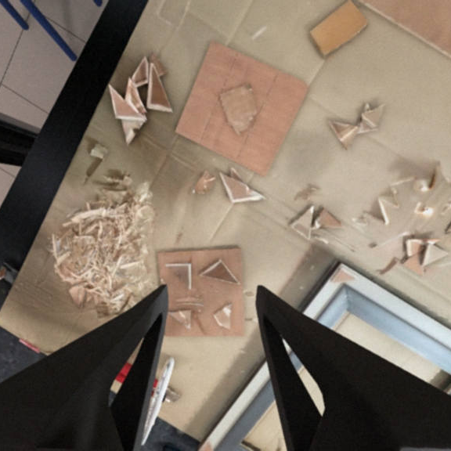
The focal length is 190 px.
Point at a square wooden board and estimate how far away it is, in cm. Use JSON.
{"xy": [266, 123], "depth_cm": 25.7}
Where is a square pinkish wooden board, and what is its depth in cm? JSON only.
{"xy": [222, 65], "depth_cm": 24.9}
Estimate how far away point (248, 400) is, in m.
0.293
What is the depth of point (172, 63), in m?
0.255
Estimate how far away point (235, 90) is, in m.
0.250
